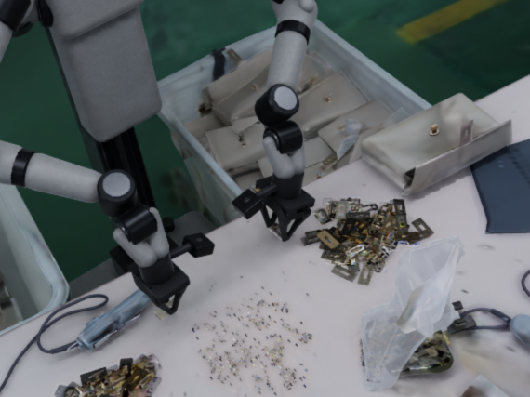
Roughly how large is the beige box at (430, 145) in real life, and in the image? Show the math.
Actual size ≈ 24.9 cm
Edges: (379, 171), (489, 116)
Size in pixels = √((489 − 379)² + (171 − 116)²) = 123 px
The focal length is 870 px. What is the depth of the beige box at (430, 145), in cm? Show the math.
Distance from the camera = focal length × actual size / size in pixels = 870 × 24.9 / 123 = 176.1 cm
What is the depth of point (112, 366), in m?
1.53
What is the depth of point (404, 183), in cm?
170.2
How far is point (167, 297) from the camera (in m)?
1.46
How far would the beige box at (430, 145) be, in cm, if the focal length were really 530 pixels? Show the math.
Distance from the camera = focal length × actual size / size in pixels = 530 × 24.9 / 123 = 107.3 cm
